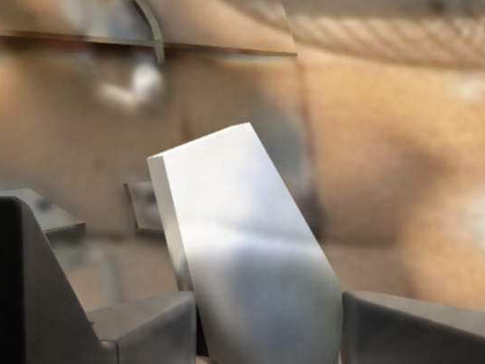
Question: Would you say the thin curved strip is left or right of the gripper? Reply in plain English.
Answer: Left, judging by the image.

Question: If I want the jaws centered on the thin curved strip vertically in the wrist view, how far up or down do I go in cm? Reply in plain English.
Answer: Should be 5.6 centimetres up.

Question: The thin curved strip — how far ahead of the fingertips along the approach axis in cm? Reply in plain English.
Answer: 18.3 centimetres forward.

